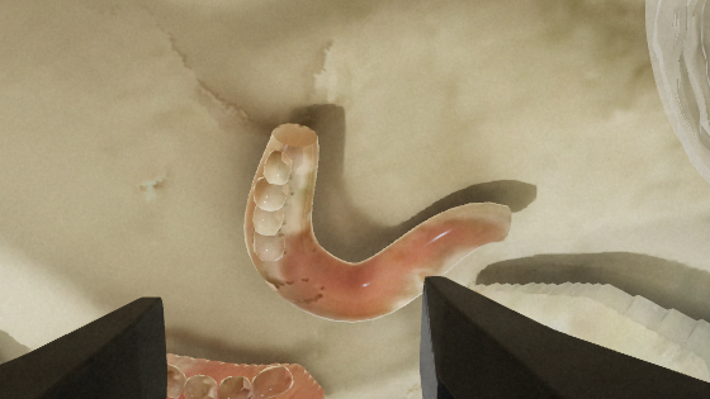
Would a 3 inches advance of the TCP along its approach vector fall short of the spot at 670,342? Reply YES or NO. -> NO.
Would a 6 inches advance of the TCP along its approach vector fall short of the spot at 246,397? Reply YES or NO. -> NO.
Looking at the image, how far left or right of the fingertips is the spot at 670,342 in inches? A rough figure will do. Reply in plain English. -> The TCP must translate sideways to align with the spot at 670,342, by 3 inches right.
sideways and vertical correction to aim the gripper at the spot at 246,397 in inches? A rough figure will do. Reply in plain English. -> The lateral and vertical move bringing the gripper in line with the spot at 246,397 is 0 inches left and 2 inches down.
